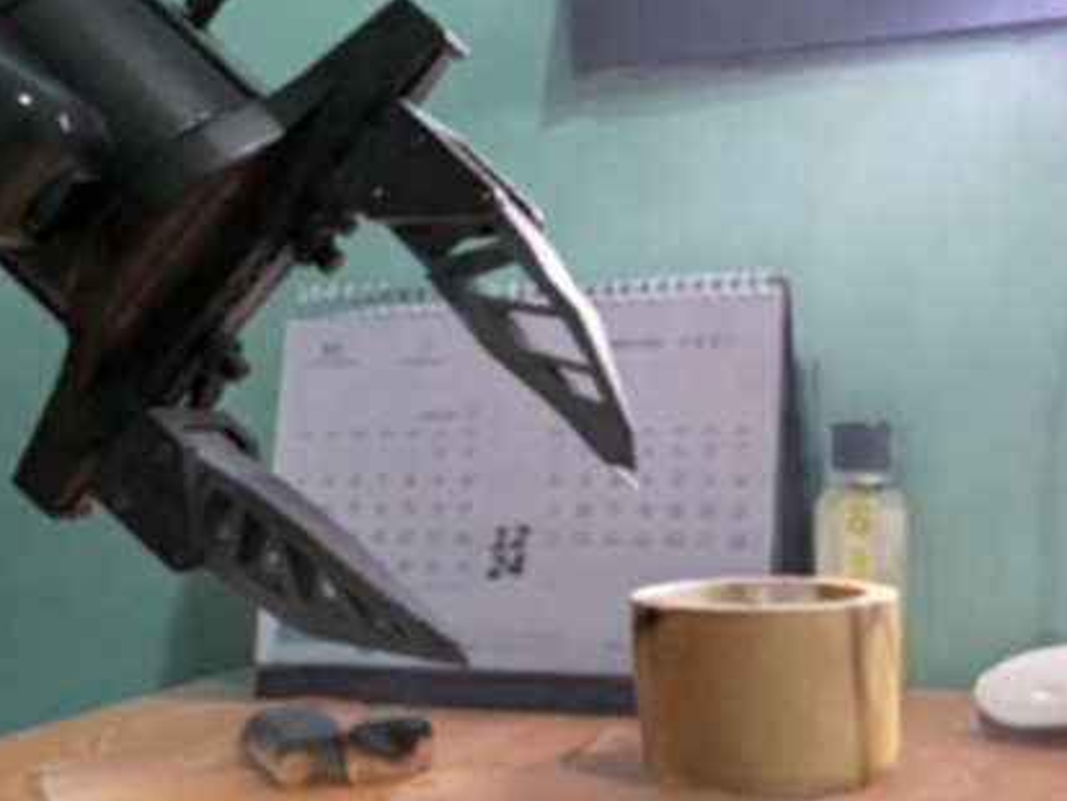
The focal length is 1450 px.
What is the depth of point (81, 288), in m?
0.318
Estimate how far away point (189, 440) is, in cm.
33.7
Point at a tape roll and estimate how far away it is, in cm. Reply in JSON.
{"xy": [727, 711], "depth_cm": 49.3}
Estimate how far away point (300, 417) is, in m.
0.687
